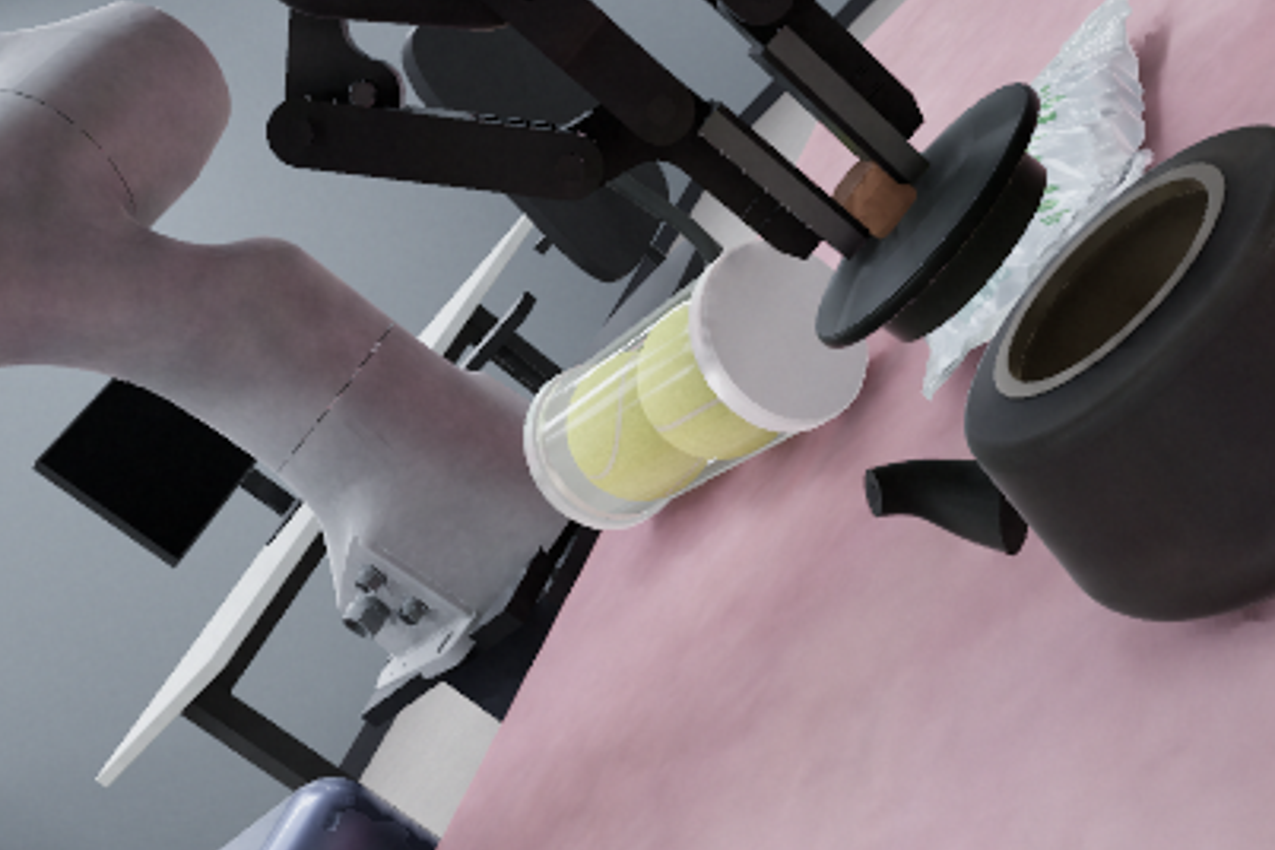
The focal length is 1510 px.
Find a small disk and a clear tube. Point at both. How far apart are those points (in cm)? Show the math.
Small disk: at (940, 261), depth: about 25.8 cm
Clear tube: at (718, 350), depth: about 54.5 cm
Offset in the image plane: about 2.6 cm
Depth offset = 54.5 - 25.8 = 28.7 cm
Total distance = sqrt(offset in the image plane^2 + depth offset^2) = sqrt(2.6^2 + 28.7^2) = 28.8 cm
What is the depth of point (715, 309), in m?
0.549
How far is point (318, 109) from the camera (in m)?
0.264
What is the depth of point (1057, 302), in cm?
33.6
